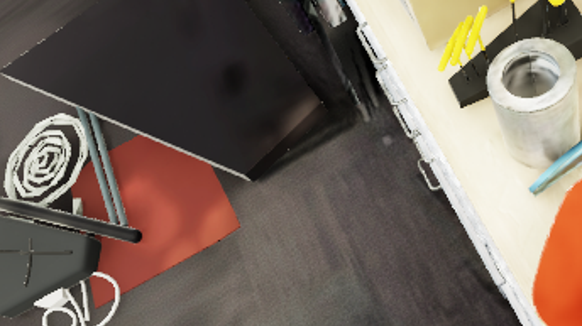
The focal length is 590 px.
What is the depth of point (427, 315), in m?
1.660
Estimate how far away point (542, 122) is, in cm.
66.4
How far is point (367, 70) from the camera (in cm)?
205.8
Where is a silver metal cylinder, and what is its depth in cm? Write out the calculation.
Location: (532, 73)
Endpoints: (492, 106), (578, 101)
Size in pixels = √((578 - 492)² + (106 - 101)²) = 86 px
Physical size ≈ 9.6 cm
Depth = focal length × physical size / size in pixels = 590 × 9.6 / 86 = 65.9 cm
